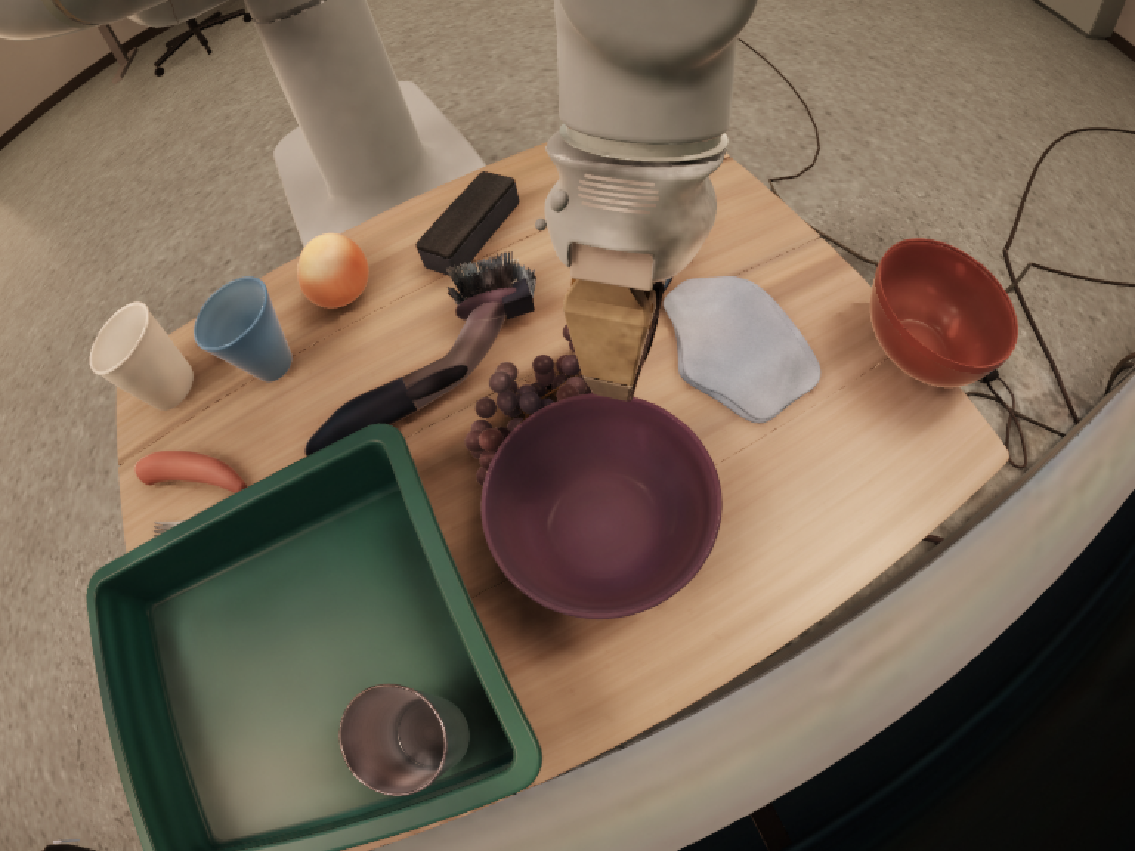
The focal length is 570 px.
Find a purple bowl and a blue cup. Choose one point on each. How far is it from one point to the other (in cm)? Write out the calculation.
Purple bowl: at (591, 541), depth ≈ 41.5 cm
Blue cup: at (243, 342), depth ≈ 43.6 cm
Difference across the image ≈ 33.9 cm
Depth difference = 43.6 - 41.5 = 2.1 cm
Total distance = sqrt(difference across the image^2 + depth difference^2) = sqrt(33.9^2 + 2.1^2) = 34.0 cm
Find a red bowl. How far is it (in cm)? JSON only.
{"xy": [949, 315], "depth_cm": 45.9}
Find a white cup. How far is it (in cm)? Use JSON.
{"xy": [126, 362], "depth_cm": 43.0}
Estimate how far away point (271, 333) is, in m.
0.467
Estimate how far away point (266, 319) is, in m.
0.452
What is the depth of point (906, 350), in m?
0.401
